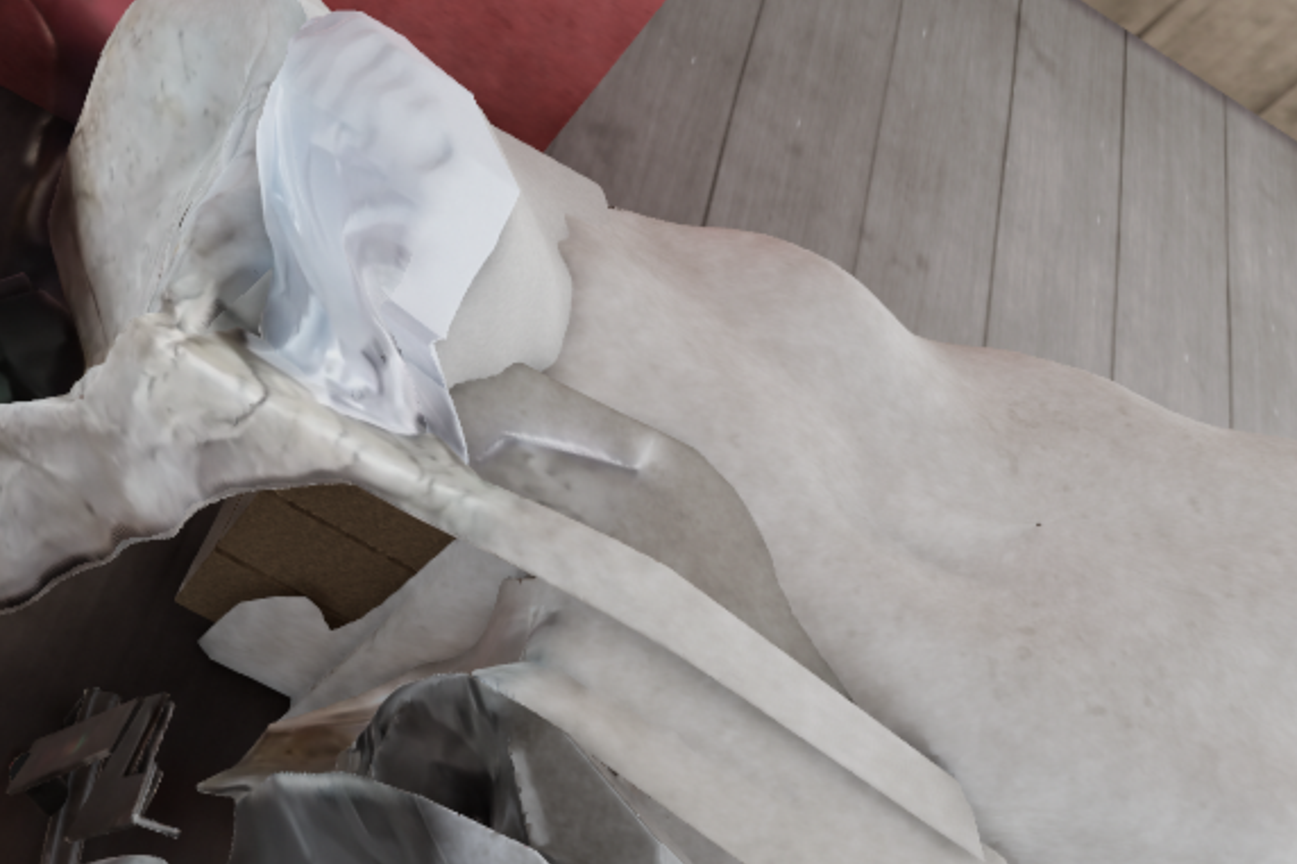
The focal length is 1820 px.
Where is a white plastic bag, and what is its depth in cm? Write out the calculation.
Pixel: (400, 221)
Opposite edges: (342, 393), (411, 43)
Size in pixels = √((411 - 342)² + (393 - 43)²) = 357 px
Physical size ≈ 18.6 cm
Depth = focal length × physical size / size in pixels = 1820 × 18.6 / 357 = 94.8 cm
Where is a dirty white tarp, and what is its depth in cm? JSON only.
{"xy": [998, 713], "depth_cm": 106.1}
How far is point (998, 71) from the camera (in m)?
2.09
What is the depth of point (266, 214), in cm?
95.9
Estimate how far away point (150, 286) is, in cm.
116.6
